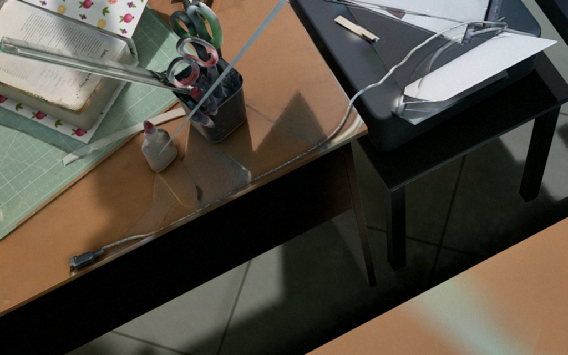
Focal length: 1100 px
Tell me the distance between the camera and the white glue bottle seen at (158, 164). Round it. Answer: 5 ft.
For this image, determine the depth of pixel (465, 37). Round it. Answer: 6 ft.
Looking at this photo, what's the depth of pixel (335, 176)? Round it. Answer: 6 ft.
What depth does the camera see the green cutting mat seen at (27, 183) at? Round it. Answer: 5 ft.
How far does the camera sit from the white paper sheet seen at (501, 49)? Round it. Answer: 6 ft.
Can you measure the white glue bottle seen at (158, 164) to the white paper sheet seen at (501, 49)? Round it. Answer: 2 ft.
